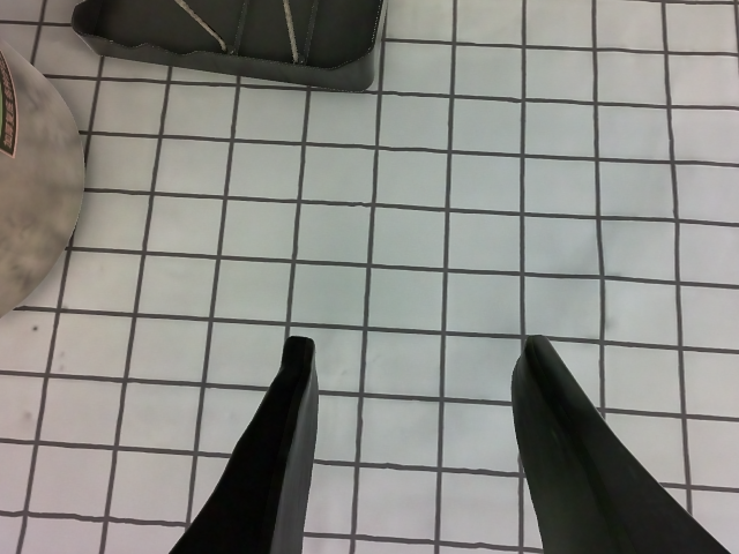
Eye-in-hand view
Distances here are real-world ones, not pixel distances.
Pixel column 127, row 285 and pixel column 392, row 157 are 18.5 centimeters apart.
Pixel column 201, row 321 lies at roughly 31.9 centimeters from the camera.
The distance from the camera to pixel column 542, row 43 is 35.1 centimeters.
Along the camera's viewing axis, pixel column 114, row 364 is 31.5 centimeters out.
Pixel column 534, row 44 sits 35.1 centimeters from the camera.
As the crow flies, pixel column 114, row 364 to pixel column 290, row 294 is 11.3 centimeters.
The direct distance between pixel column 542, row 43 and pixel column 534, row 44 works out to 0.5 centimeters.
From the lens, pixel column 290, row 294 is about 32.1 centimeters away.
